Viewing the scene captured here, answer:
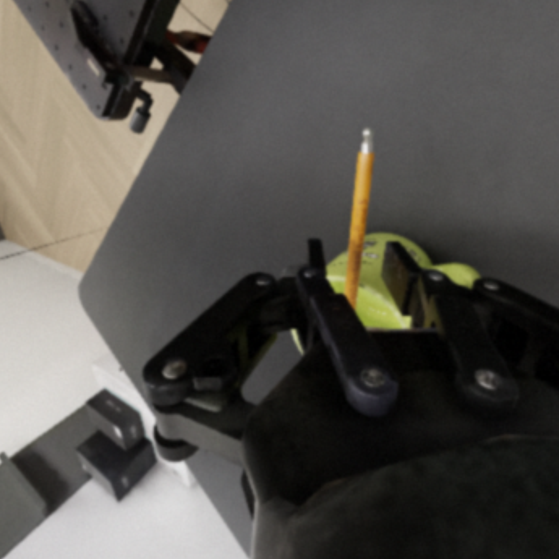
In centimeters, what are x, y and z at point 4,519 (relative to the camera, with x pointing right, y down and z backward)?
(-80.8, 68.5, -108.2)

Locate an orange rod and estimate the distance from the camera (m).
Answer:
(355, 232), 0.166 m

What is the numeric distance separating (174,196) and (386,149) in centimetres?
26.9

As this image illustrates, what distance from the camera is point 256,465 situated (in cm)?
6.6

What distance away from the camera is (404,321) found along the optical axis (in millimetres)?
183

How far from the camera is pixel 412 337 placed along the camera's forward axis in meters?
0.095

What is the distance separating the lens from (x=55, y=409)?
4.667 feet

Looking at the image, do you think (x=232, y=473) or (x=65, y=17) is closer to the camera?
(x=65, y=17)

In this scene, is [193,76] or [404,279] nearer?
[404,279]

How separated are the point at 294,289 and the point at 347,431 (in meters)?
0.063

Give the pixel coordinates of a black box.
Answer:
(112,465)

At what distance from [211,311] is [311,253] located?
0.061 metres

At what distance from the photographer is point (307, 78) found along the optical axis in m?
0.241

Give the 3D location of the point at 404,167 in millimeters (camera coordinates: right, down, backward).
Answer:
(98, -90, -232)

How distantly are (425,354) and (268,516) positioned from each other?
56 mm

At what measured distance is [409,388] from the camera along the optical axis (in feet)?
0.259

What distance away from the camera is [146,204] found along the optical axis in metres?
0.433

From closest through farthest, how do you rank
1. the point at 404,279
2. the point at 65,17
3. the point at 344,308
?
the point at 344,308 < the point at 404,279 < the point at 65,17

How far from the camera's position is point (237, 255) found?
37.5 centimetres
